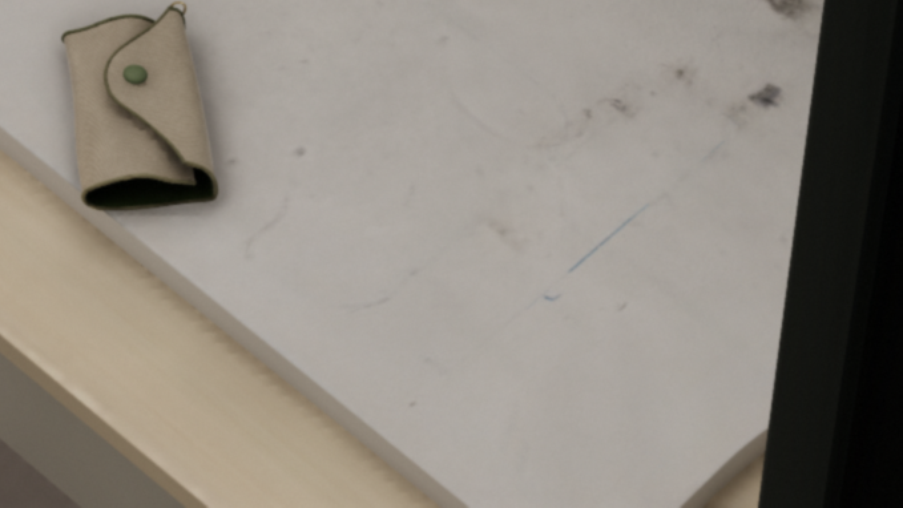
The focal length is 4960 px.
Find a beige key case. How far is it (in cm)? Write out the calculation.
Pixel: (123, 133)
Edges: (74, 122), (201, 99)
Span in pixels = √((201 - 74)² + (122 - 99)²) = 129 px
True span ≈ 6.3 cm
Depth = focal length · true span / span in pixels = 4960 · 6.3 / 129 = 242.2 cm
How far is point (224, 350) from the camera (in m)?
2.36
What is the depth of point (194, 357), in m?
2.36
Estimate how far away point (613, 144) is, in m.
2.42
